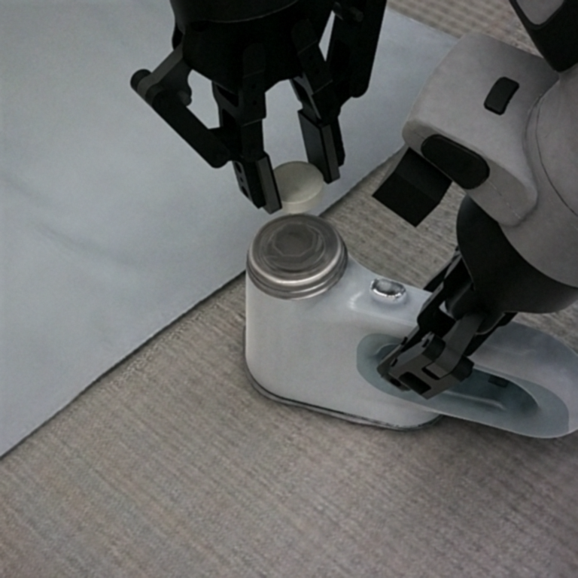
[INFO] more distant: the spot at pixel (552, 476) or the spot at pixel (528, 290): spot at pixel (552, 476)
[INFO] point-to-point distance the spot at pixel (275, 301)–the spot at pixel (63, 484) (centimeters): 16.6
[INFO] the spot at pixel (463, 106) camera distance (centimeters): 66.1
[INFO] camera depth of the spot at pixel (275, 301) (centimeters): 82.0
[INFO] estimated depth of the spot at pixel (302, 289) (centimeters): 81.1
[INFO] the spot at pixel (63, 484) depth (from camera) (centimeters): 86.2
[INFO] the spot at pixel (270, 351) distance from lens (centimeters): 85.2
